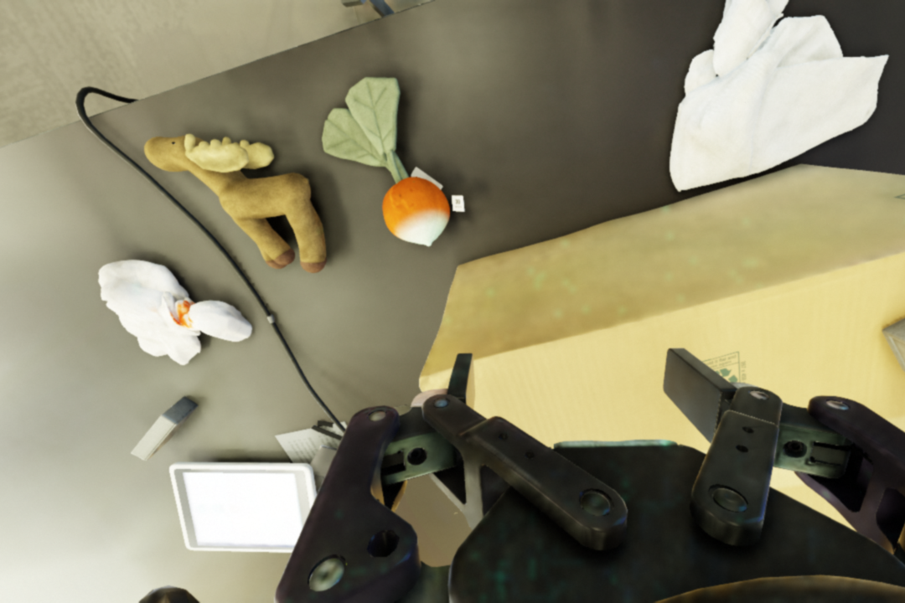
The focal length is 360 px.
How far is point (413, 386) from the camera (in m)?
0.62
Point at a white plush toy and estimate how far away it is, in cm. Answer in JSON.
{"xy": [178, 326], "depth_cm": 52.4}
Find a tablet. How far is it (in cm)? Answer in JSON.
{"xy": [246, 524], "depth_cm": 68.3}
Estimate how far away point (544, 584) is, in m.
0.06
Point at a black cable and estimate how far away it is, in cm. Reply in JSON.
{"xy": [89, 123], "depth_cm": 44.3}
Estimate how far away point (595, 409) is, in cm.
30.3
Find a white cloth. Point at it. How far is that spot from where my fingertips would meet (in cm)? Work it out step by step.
Where the fingertips would meet: at (564, 357), depth ≈ 17.2 cm
White cloth: at (806, 106), depth ≈ 40.8 cm
Forward = object depth − fingertip depth = 40.8 − 17.2 = 23.6 cm
Right of the fingertips ≈ 32.1 cm
Down from the fingertips ≈ -24.8 cm
Straight-line distance = √(forward² + right² + down²) = √(23.6² + 32.1² + (-24.8)²) = 46.9 cm
